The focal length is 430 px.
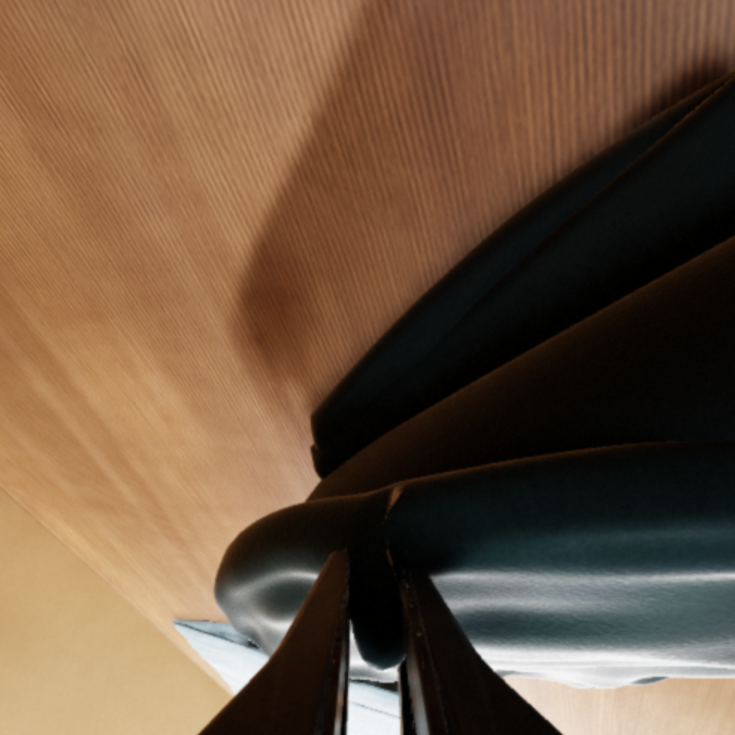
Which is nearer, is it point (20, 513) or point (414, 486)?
point (414, 486)

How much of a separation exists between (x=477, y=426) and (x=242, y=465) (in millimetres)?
165

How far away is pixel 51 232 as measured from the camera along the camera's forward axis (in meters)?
0.174

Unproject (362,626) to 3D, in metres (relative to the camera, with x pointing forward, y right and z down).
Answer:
(0.076, -0.001, 0.047)

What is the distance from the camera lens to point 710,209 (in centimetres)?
9.4

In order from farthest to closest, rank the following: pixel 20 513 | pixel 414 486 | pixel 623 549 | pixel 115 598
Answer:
pixel 115 598 → pixel 20 513 → pixel 414 486 → pixel 623 549

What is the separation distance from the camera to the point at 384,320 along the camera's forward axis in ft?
0.550

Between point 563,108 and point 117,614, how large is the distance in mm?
467

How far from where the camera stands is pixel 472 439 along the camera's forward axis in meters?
0.107

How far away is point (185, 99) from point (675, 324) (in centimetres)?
14.9

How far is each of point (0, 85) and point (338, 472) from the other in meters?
0.180

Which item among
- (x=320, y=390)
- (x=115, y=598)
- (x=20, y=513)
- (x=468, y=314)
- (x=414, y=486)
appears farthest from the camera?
(x=115, y=598)

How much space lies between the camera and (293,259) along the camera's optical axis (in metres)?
0.160

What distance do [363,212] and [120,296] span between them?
0.115 m

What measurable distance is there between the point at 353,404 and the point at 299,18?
126 millimetres

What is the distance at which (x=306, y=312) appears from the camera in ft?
0.566

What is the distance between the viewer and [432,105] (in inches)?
4.90

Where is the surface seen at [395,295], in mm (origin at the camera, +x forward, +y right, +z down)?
(161, 10, -27)

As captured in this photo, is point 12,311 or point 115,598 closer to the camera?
point 12,311

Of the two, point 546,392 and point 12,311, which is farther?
point 12,311

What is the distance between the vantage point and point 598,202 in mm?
110

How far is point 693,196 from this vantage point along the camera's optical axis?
0.311 feet

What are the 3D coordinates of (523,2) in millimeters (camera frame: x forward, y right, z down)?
(108, 39, -92)
